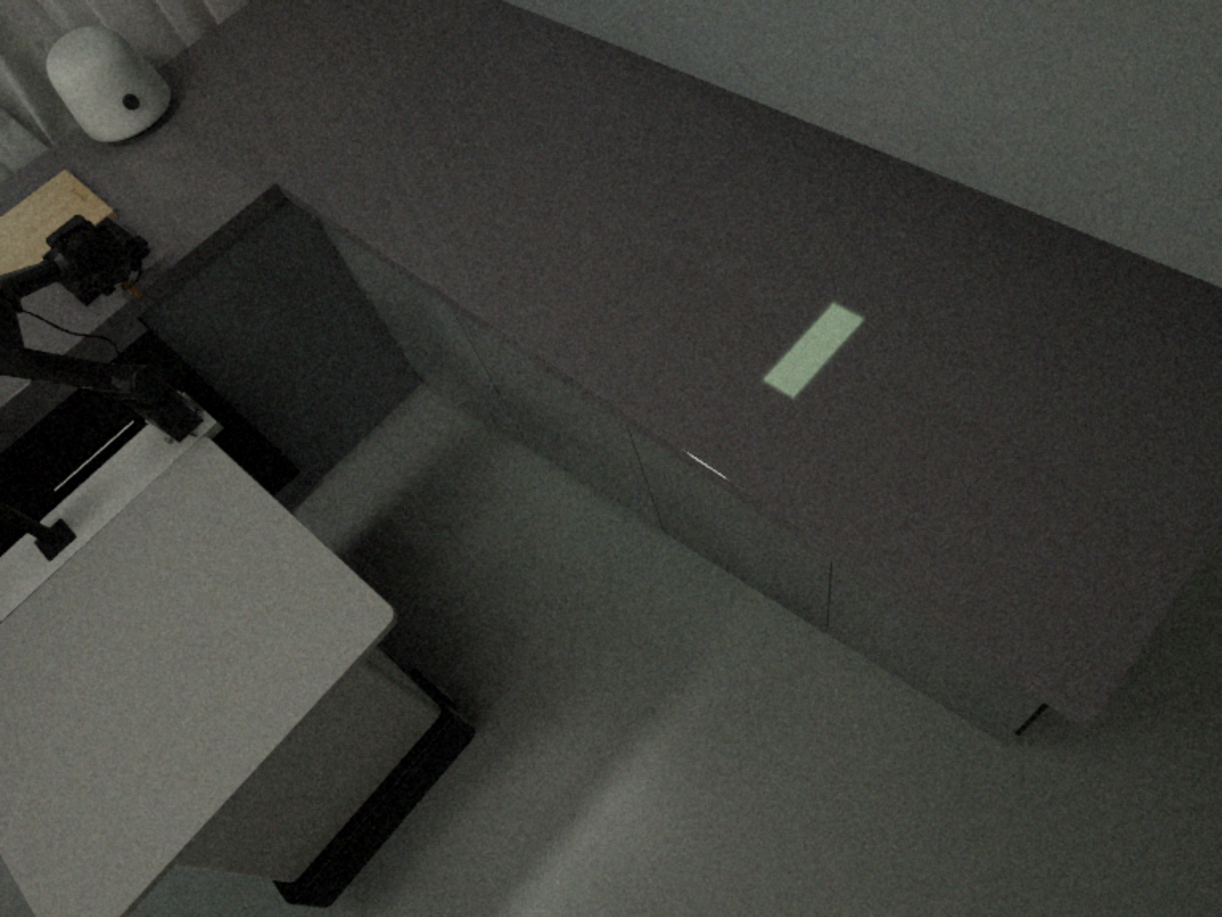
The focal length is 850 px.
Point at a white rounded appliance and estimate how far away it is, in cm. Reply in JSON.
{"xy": [124, 81], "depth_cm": 178.0}
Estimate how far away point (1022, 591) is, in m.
1.017
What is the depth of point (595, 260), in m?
1.420
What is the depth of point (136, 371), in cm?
141.6
